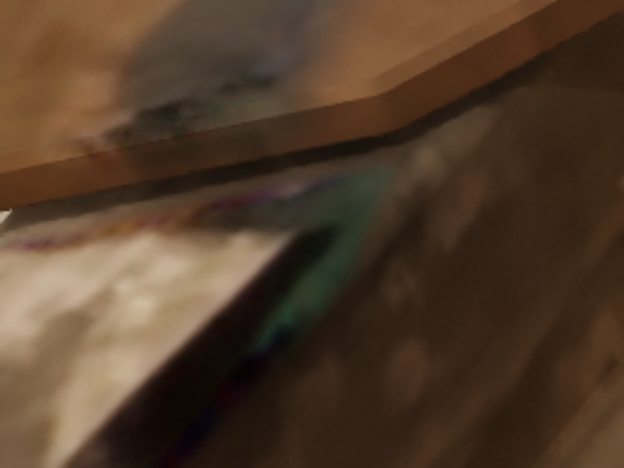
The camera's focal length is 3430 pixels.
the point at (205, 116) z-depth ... 69.2 cm.
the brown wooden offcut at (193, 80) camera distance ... 70.2 cm.
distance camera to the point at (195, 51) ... 70.9 cm.
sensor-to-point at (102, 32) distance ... 72.6 cm.
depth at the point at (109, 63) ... 71.7 cm.
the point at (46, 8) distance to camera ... 74.1 cm.
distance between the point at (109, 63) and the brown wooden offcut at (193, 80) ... 2.4 cm.
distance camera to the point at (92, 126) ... 70.2 cm.
